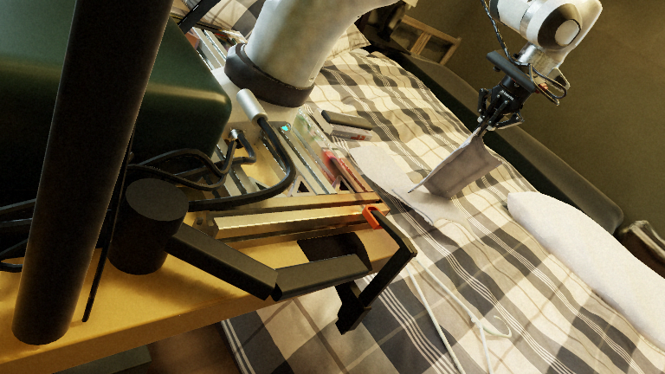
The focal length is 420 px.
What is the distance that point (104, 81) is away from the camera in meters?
0.18

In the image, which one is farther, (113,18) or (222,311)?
(222,311)

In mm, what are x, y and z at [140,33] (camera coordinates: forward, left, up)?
(175, 80, 64)

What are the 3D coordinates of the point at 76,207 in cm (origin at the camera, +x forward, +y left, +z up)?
(22.1, 13.4, -1.1)

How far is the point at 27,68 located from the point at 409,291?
0.72m

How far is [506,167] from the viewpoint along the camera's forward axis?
177.3 centimetres

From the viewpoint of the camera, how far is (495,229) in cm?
132.0

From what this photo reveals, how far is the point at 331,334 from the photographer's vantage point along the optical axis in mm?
716

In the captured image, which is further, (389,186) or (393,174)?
(393,174)

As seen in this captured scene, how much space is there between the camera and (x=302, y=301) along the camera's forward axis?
0.75 metres

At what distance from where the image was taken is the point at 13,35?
31.7 centimetres

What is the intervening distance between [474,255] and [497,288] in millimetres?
105

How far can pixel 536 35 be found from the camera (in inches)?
32.54

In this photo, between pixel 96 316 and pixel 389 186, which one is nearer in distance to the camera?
pixel 96 316

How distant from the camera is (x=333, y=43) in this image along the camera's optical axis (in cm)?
58.1

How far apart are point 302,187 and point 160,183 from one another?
210mm

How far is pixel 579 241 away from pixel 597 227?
0.900ft
